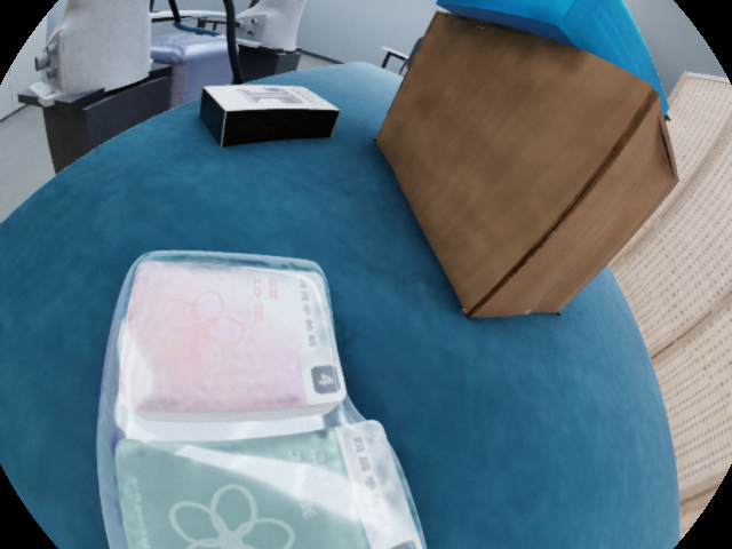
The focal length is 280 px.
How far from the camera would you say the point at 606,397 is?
167 mm

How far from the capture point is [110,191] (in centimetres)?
11.6

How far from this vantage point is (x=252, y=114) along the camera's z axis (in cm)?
17.6

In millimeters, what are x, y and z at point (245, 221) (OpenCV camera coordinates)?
(-66, -29, 144)

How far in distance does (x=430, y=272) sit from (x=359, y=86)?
476 millimetres

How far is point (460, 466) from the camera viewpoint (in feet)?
0.33

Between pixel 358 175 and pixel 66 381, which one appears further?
pixel 358 175

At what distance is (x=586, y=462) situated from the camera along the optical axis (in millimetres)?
118

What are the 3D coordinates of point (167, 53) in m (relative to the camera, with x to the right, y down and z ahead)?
(-0.315, -0.352, 0.273)

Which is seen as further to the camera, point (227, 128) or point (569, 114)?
point (227, 128)

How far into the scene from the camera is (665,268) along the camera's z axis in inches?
24.27

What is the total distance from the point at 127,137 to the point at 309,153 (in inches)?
6.17

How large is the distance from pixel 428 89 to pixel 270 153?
141mm

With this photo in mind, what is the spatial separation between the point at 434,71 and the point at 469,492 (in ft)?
0.94

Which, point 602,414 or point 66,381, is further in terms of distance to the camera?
point 602,414

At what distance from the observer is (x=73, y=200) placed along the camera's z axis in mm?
100

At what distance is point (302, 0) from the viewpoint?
1.452 feet
